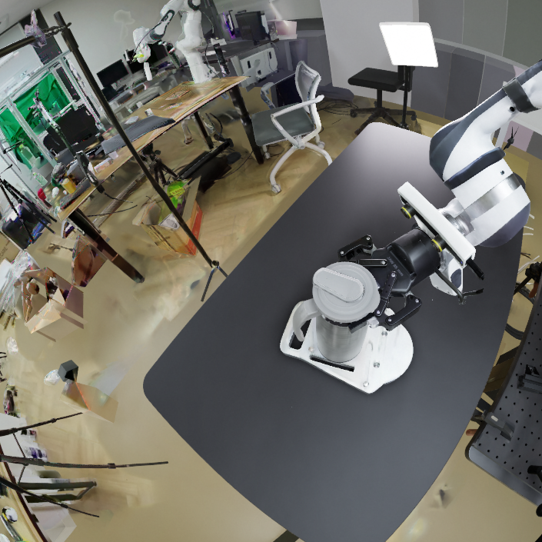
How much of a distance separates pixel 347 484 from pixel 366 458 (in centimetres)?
6.5

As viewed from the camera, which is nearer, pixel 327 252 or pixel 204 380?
pixel 204 380

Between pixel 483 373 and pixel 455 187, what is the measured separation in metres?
0.421

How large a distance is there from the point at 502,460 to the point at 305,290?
0.627m

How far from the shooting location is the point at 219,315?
0.663 metres

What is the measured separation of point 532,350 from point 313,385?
0.544 metres

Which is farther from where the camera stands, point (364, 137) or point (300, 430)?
point (364, 137)

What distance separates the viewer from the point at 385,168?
2.650ft

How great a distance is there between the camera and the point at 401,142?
0.869 meters

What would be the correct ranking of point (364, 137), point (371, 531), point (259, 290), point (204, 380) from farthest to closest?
point (364, 137) → point (259, 290) → point (204, 380) → point (371, 531)

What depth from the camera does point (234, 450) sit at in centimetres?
48.2

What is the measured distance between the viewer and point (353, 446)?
1.433 ft

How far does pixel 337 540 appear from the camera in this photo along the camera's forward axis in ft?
1.080

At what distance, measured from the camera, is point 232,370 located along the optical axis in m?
0.581

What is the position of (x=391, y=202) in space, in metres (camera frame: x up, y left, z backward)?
(0.202, -0.355, -0.726)

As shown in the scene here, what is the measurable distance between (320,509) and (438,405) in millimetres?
317

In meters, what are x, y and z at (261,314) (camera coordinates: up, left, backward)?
(-0.104, 0.024, -0.638)

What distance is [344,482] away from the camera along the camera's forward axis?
400 mm

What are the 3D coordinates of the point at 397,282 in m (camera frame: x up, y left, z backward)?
(-0.016, -0.177, -0.349)

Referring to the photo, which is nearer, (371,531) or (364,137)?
(371,531)

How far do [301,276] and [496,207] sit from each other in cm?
47.6

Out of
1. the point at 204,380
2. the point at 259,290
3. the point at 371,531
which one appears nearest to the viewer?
the point at 371,531

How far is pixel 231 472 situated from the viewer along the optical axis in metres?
0.455
